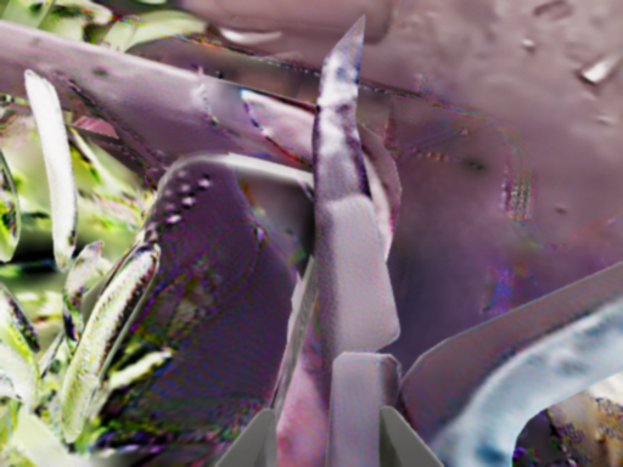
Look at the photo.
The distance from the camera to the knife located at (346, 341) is 6 in.
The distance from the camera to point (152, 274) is 5 in.
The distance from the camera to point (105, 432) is 6 in.
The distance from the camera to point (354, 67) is 7 in.
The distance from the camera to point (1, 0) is 18 in.
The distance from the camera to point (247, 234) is 7 in.
